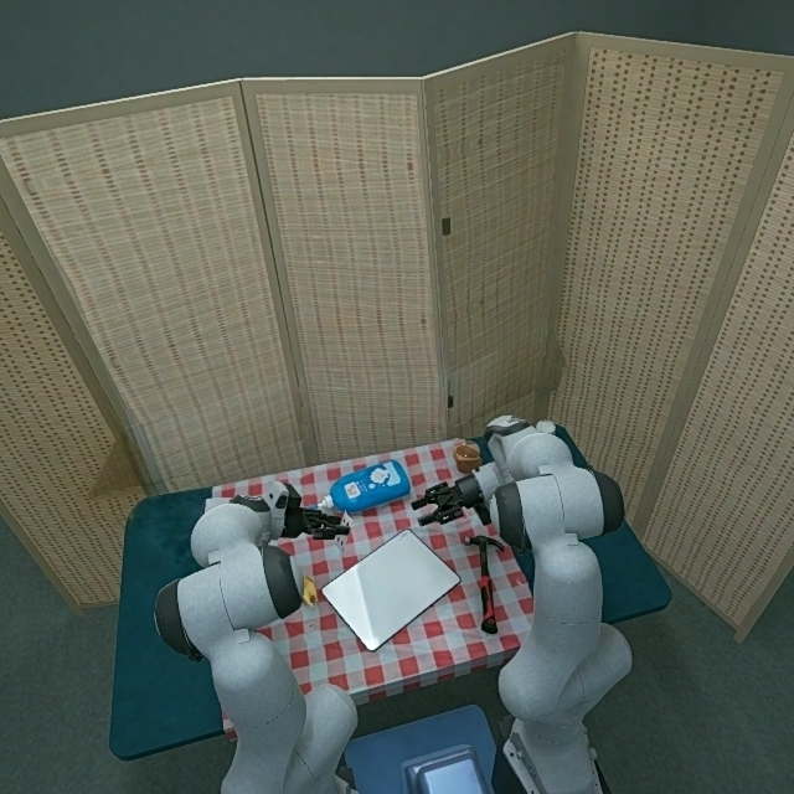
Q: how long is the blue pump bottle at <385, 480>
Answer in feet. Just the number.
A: 0.8
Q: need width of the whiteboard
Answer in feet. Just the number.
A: 1.0
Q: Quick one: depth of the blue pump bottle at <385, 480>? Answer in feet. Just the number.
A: 6.1
